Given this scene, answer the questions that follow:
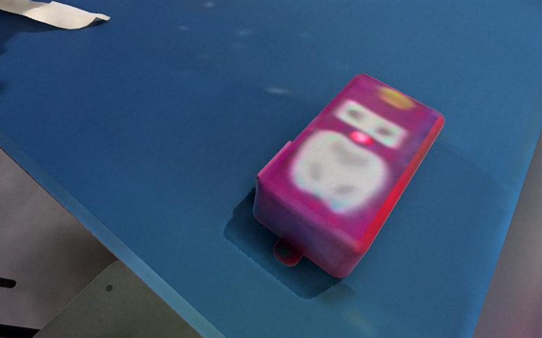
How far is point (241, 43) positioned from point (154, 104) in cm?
8.5

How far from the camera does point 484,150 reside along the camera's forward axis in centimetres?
20.6

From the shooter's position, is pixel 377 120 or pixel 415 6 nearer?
pixel 377 120

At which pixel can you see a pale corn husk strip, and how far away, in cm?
[33, 11], 23.5 cm

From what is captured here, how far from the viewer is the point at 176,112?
20.6 cm

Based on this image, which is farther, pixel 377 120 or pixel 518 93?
pixel 518 93

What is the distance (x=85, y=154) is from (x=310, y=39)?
0.594 feet

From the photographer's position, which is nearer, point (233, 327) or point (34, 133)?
point (233, 327)

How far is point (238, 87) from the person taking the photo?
221 millimetres

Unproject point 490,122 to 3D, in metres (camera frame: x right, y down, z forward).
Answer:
(0.149, -0.032, 0.220)

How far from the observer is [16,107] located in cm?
19.9

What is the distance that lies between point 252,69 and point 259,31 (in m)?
0.04

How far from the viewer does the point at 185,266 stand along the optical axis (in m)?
0.15

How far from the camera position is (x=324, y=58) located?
244 millimetres

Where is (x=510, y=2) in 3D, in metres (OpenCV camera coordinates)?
(0.226, -0.158, 0.307)

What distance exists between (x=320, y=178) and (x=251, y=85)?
107 millimetres

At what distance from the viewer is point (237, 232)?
0.542ft

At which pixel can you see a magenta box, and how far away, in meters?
(364, 132), 0.161 meters

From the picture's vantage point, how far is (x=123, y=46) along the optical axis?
0.24 metres
